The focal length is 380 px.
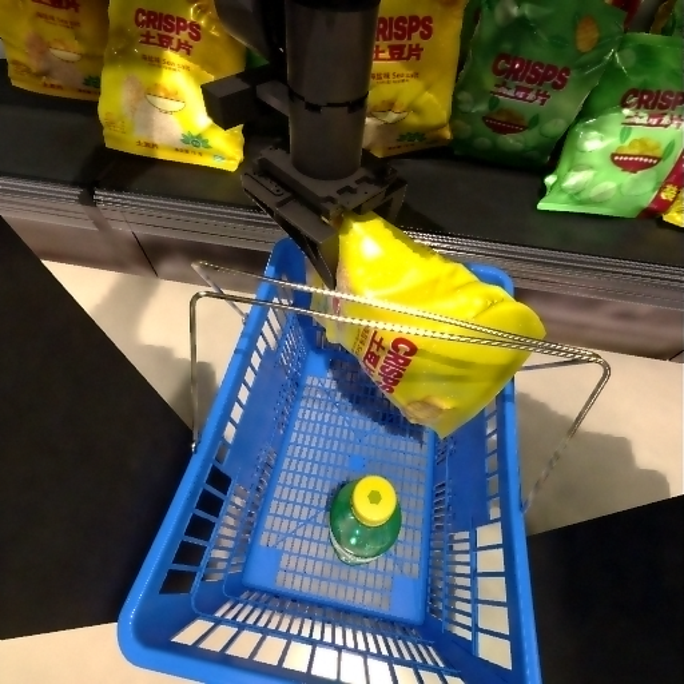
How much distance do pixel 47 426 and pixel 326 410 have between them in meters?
0.383

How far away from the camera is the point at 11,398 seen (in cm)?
15.9

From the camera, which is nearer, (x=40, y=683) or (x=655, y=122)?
(x=40, y=683)

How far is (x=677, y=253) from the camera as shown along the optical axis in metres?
0.446

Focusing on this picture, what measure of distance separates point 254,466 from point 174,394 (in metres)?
0.204

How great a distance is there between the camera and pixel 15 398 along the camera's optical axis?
0.528 feet

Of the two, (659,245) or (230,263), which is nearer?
(659,245)

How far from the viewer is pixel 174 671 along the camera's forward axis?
23.9 centimetres

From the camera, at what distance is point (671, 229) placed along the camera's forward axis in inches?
18.49

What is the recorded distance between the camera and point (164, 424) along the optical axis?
28.8cm

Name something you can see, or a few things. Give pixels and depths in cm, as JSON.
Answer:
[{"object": "green snack bag", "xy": [543, 63], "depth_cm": 40.2}, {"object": "green bottle", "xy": [373, 505], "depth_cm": 25.4}, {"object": "blue shopping basket", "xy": [158, 621], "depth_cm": 27.5}]

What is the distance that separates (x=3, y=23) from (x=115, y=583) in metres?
0.695

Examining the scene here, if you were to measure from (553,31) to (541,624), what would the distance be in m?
0.604

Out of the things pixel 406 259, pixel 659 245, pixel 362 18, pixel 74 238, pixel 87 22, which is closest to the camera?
pixel 362 18

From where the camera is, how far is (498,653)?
1.311 feet

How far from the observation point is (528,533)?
0.463 metres

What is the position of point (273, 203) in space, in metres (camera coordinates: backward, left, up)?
(-0.305, 0.056, 0.112)

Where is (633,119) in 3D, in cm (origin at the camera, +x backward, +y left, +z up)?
(-42.3, -32.6, 24.9)
